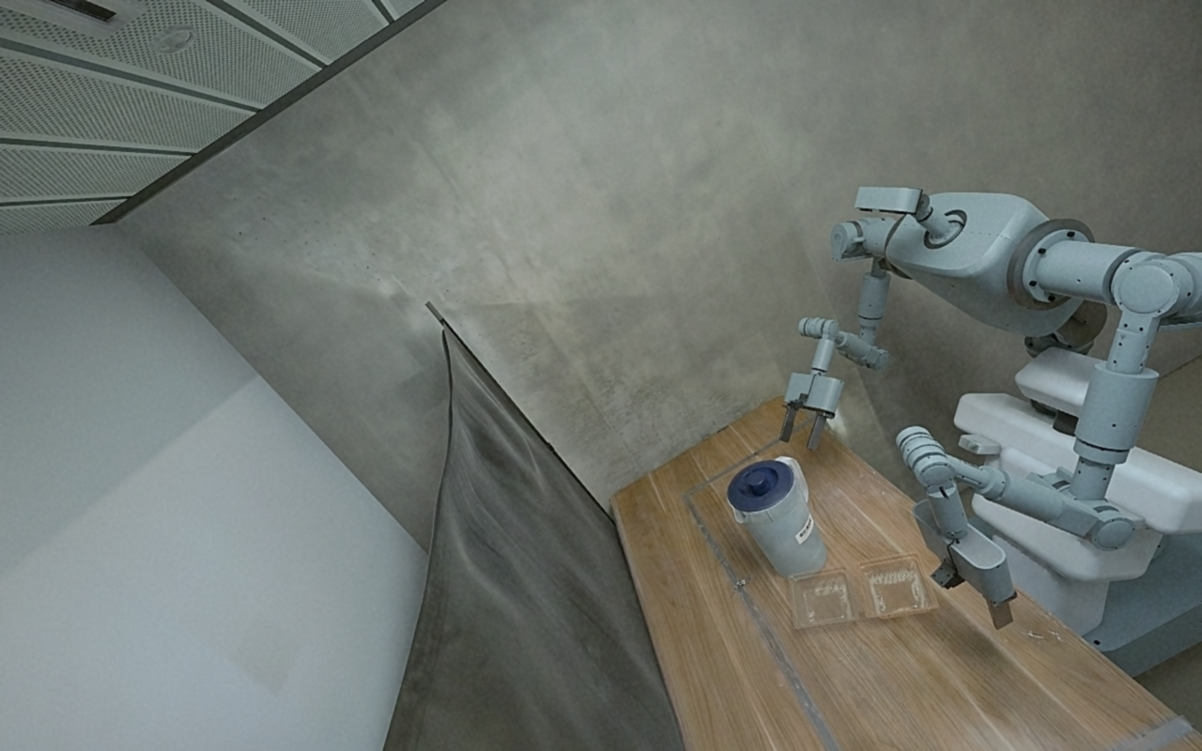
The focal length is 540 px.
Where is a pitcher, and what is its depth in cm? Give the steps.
Location: (779, 528)
Edges: (747, 530), (809, 509)
Span in the image = √((809 - 747)² + (530 - 509)²) = 65 px
Real span ≈ 14.8 cm
Distance = focal length × real span / span in the image = 540 × 14.8 / 65 = 123.0 cm
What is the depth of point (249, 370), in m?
1.626
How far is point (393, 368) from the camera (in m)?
1.714
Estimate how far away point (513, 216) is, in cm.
160.9
